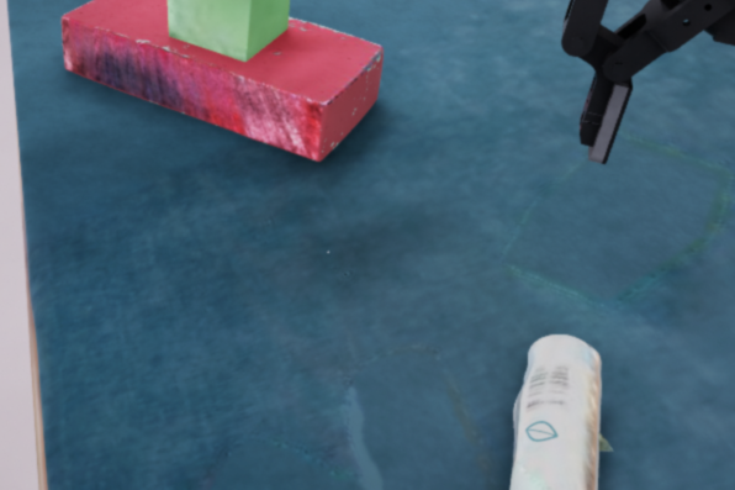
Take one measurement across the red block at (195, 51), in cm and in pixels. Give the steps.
True size ≈ 24.4 cm
Edge pixels: (72, 11), (368, 109)
Size in the image = √((368 - 72)² + (109 - 11)²) = 312 px
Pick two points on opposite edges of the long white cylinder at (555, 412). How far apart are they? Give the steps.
True size ≈ 4.1 cm
Edge pixels: (514, 410), (600, 415)
Size in the image = √((600 - 514)² + (415 - 410)²) = 86 px
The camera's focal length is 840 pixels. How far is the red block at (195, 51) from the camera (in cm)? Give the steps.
Depth = focal length × true size / size in the image = 840 × 24.4 / 312 = 65.7 cm
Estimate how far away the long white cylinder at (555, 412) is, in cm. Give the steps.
Depth = focal length × true size / size in the image = 840 × 4.1 / 86 = 40.0 cm
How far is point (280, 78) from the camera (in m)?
0.60
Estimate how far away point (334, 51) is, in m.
0.65
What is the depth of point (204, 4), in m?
0.61
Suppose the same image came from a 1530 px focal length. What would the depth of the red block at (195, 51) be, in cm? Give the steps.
Depth = focal length × true size / size in the image = 1530 × 24.4 / 312 = 119.7 cm
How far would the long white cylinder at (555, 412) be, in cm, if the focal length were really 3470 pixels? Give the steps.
Depth = focal length × true size / size in the image = 3470 × 4.1 / 86 = 165.4 cm
